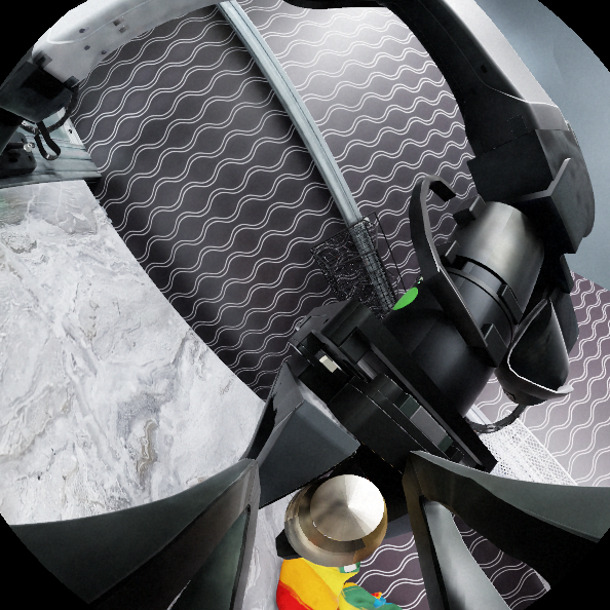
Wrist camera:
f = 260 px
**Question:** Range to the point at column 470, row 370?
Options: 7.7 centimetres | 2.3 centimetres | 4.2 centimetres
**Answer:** 7.7 centimetres

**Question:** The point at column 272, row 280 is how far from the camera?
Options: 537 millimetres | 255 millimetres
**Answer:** 537 millimetres

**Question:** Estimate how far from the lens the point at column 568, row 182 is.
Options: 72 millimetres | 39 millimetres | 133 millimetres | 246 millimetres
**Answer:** 72 millimetres

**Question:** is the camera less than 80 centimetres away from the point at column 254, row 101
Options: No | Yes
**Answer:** Yes

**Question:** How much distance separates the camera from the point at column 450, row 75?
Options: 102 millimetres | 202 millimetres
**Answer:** 102 millimetres

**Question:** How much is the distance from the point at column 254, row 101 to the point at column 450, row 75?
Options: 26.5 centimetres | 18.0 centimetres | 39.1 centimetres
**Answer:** 39.1 centimetres

